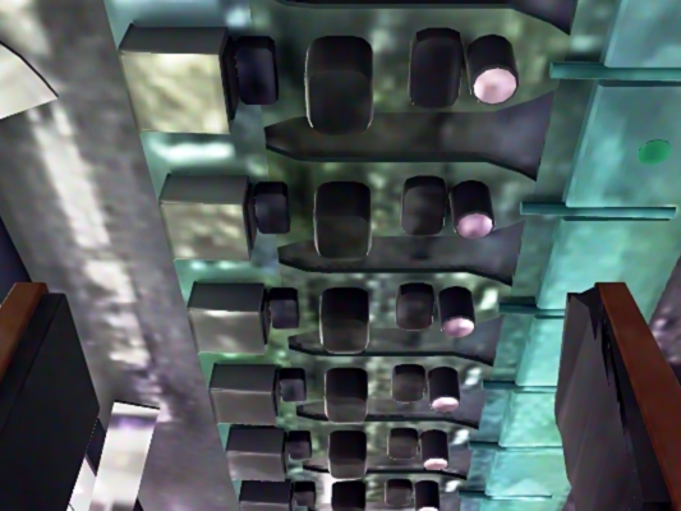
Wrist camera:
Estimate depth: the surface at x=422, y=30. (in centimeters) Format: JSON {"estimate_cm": 11.2}
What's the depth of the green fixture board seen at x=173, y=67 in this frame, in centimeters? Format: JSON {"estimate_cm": 10.8}
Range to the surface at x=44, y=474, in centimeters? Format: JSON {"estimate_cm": 10.6}
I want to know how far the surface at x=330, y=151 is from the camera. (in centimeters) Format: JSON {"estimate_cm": 13.2}
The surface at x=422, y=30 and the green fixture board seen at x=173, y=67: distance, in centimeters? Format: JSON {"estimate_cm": 3.5}
